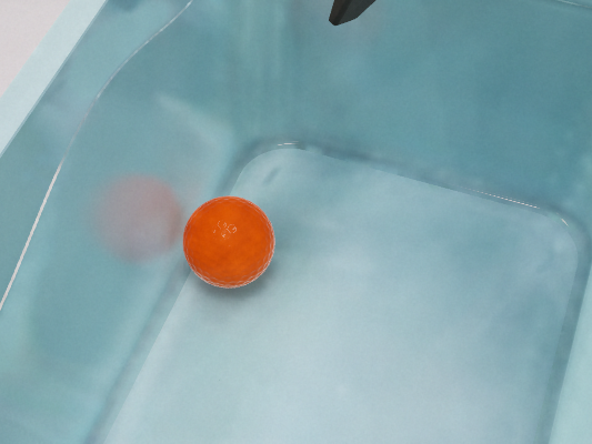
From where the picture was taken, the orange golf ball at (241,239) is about 543 millimeters away.
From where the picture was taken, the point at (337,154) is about 628 millimeters away.
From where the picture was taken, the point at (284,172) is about 620 millimeters away.
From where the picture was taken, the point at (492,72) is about 559 millimeters away.
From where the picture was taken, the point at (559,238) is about 596 millimeters away.
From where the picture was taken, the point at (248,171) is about 620 millimeters away.
